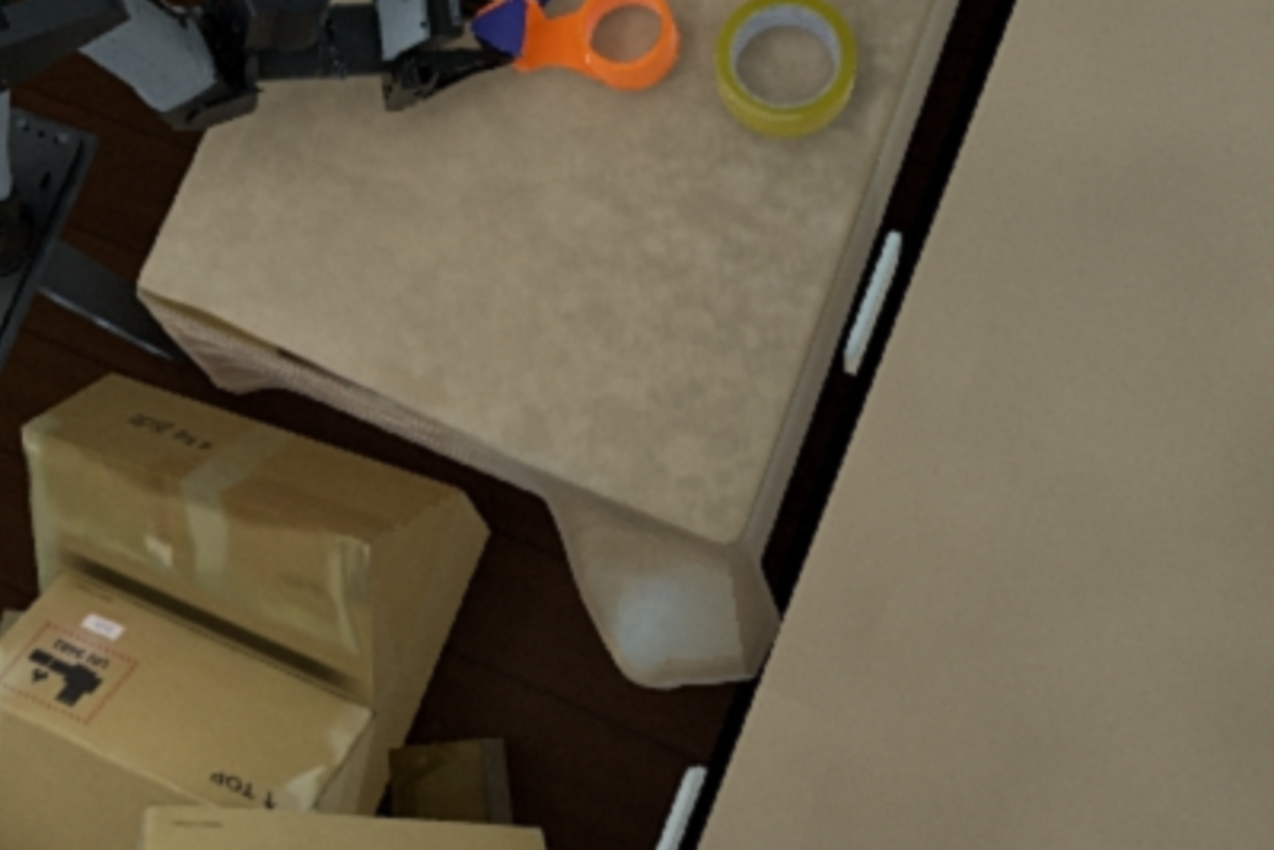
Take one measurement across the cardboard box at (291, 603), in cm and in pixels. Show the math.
True size ≈ 40.6 cm
Edge pixels: (29, 497), (436, 663)
Size in the image = √((436 - 29)² + (663 - 497)²) = 440 px
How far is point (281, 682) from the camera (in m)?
1.692
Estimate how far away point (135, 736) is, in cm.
161.3
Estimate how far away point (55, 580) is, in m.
1.755
